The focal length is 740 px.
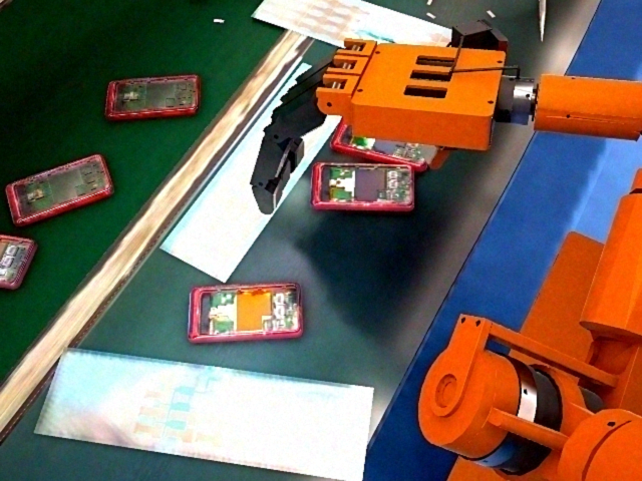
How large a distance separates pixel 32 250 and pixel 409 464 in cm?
85.5

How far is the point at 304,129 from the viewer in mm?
686

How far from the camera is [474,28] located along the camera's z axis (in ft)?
2.342

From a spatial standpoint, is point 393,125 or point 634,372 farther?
point 393,125

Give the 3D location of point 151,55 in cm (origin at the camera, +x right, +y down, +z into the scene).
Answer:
(-23.7, -25.9, 103.2)

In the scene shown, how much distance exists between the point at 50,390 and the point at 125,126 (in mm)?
364

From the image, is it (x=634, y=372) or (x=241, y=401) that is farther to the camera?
(x=241, y=401)

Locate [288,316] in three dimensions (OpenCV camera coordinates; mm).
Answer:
(-35, 82, 800)

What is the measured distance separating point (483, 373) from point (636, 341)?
14.0 cm

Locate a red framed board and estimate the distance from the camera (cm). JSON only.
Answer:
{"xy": [354, 192], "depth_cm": 88.0}

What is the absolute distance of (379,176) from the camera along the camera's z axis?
891mm

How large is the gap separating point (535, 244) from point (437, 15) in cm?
75.8

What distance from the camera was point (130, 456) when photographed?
0.735 metres

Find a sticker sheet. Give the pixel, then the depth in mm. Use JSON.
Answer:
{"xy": [137, 403], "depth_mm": 761}

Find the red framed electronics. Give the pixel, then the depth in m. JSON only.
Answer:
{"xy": [178, 90], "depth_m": 0.984}

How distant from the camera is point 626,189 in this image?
171.8 cm

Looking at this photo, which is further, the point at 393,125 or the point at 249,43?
the point at 249,43

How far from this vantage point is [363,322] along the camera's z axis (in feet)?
2.629

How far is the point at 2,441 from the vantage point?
75.1 cm

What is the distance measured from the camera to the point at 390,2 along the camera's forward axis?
1.063 m
